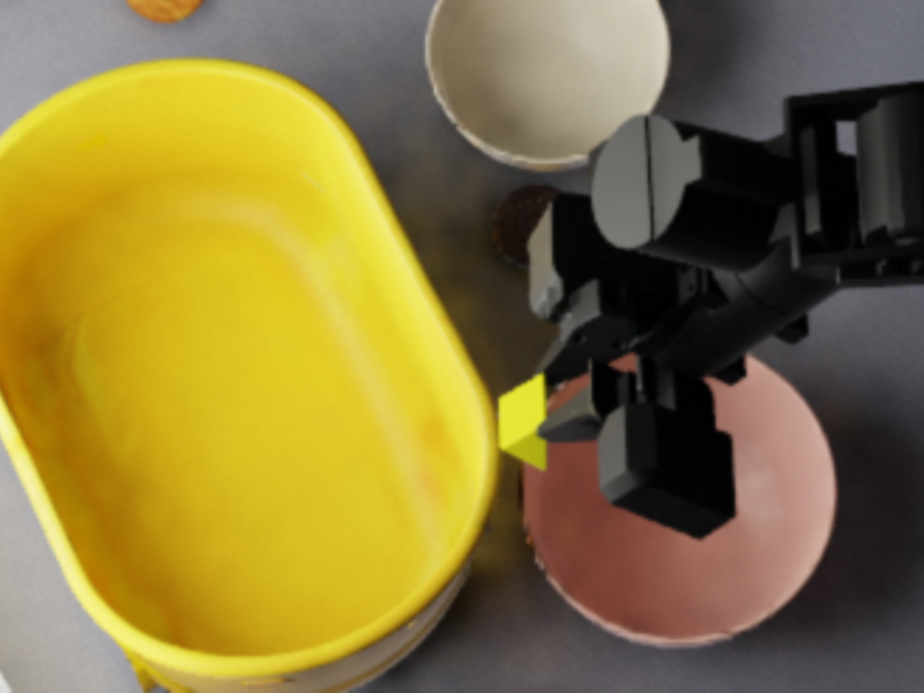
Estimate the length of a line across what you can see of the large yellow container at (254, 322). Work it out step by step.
Actual span ≈ 31.0 cm
Opposite edges: (78, 84), (374, 676)
Span in the image = sqrt((374 - 78)^2 + (676 - 84)^2) = 662 px
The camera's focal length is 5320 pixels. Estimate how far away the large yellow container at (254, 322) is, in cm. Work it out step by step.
Distance from the camera = focal length * actual span / span in the image = 5320 * 31.0 / 662 = 249.1 cm
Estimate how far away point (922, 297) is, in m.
2.595
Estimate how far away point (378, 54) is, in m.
2.646
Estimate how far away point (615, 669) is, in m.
2.534
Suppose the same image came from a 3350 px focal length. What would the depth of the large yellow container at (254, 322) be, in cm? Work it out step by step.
Distance from the camera = focal length * actual span / span in the image = 3350 * 31.0 / 662 = 156.9 cm
